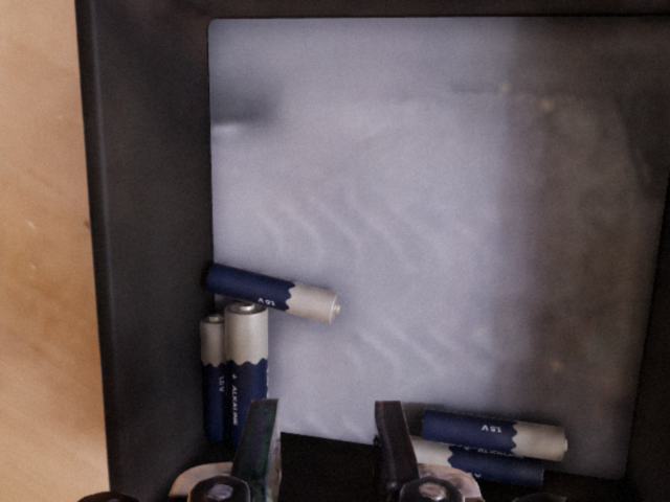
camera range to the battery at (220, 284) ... 20.6 centimeters
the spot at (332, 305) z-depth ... 19.9 centimeters
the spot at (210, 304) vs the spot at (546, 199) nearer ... the spot at (546, 199)
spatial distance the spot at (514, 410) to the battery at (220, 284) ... 10.3 centimeters
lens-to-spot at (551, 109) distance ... 18.1 centimeters
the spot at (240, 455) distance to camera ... 13.4 centimeters
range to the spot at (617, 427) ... 19.7 centimeters
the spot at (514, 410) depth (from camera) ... 20.3 centimeters
